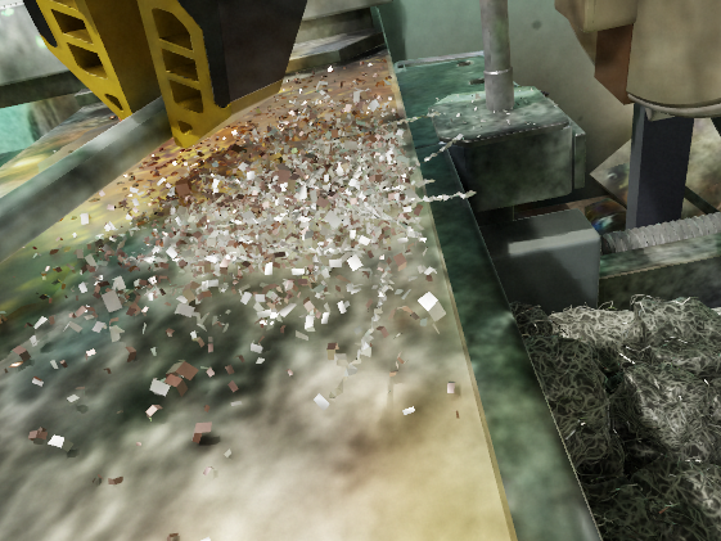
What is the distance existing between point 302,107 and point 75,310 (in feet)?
0.515

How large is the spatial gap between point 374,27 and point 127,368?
0.302 meters

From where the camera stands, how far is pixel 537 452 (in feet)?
0.435

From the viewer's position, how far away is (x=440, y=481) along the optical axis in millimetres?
80

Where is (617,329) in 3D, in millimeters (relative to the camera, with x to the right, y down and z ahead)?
(148, 34, 290)

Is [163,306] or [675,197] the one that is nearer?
[163,306]

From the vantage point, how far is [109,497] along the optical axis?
0.307 ft

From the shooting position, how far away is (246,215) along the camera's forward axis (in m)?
0.167

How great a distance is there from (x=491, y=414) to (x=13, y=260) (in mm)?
162

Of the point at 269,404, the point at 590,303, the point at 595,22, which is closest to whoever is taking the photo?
the point at 269,404

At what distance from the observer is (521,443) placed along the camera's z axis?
0.446 feet

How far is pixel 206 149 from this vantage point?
24.3 cm

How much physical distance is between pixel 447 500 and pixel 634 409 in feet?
0.619

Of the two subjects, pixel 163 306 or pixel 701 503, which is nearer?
pixel 163 306

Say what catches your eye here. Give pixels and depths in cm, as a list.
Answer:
- grey metal cylinder [496, 102]: 33.2 cm

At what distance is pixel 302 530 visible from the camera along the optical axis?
0.079 m

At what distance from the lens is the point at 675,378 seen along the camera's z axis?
0.742 feet

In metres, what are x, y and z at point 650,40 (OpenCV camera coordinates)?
(0.073, -0.058, 0.130)
